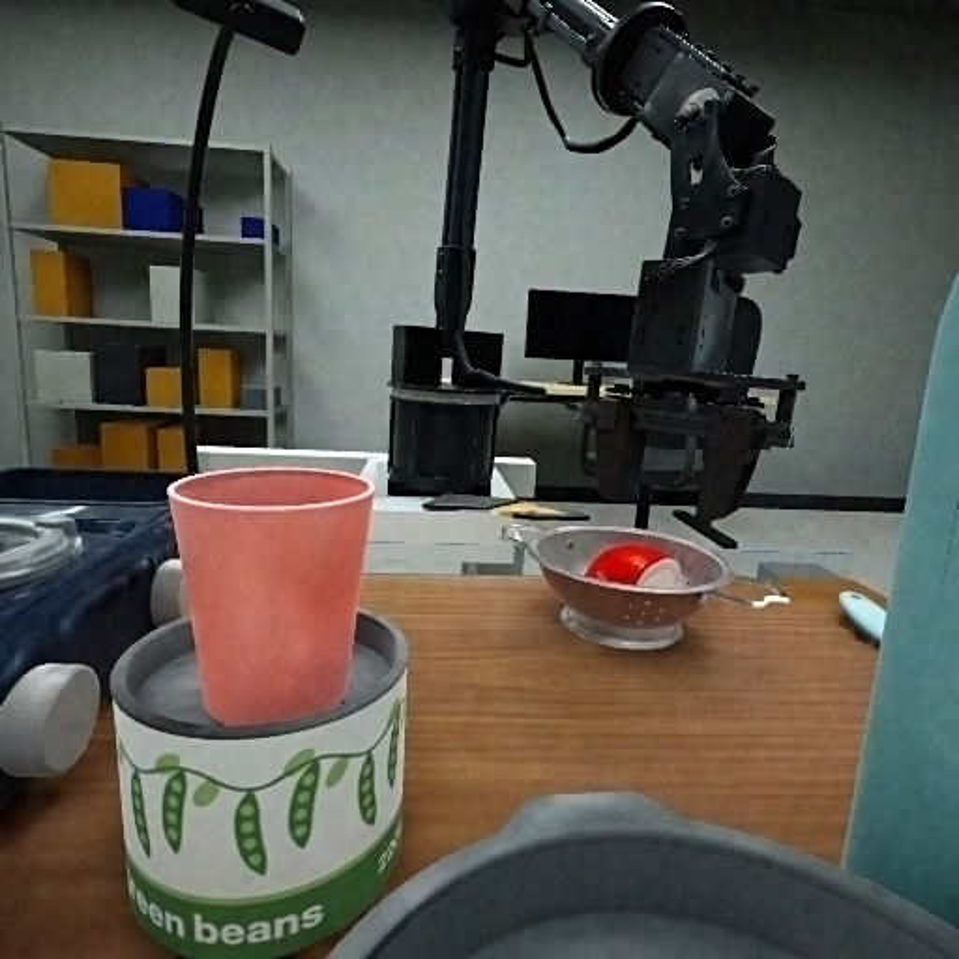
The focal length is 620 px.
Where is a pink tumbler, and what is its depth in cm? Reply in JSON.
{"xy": [287, 639], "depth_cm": 12.6}
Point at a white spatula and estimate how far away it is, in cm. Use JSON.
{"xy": [866, 613], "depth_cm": 31.1}
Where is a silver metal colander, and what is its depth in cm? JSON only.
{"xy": [583, 611], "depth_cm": 28.0}
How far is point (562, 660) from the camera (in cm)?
26.7
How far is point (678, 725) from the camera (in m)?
0.22
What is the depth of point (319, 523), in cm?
12.2
